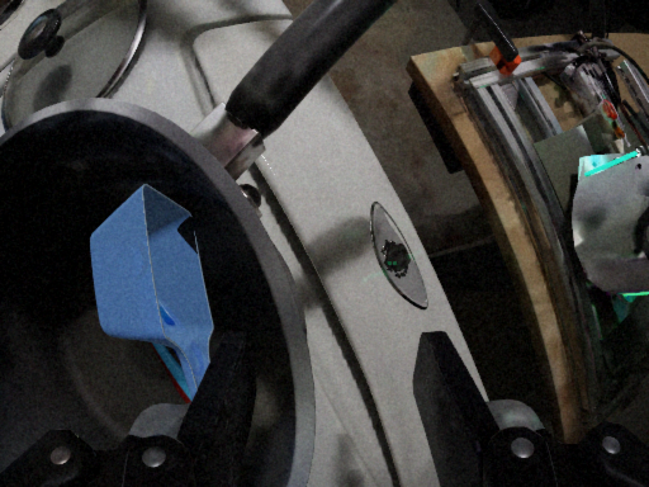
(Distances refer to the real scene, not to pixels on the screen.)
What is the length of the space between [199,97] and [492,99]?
31.2 cm

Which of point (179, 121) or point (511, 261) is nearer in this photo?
point (179, 121)

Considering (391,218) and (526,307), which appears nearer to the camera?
(391,218)

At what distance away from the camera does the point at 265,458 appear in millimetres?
135

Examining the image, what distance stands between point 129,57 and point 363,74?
45.50 inches

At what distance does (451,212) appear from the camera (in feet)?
3.672

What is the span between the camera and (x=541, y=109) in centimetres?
32.3

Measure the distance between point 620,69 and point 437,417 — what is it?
2.394 feet

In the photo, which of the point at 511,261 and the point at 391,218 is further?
the point at 511,261

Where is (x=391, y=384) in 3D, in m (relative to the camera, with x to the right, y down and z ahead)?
(0.046, 0.098, 0.208)

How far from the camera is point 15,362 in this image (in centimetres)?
12.3

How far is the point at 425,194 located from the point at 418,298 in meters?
0.946

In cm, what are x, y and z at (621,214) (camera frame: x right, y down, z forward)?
(27.8, -2.7, 21.2)

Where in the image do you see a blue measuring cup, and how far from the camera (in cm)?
(146,242), 13.0 cm

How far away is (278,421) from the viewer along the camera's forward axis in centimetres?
17.0

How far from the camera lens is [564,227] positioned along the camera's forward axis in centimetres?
30.1

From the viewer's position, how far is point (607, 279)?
0.820 ft

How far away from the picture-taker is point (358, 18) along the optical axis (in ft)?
0.276
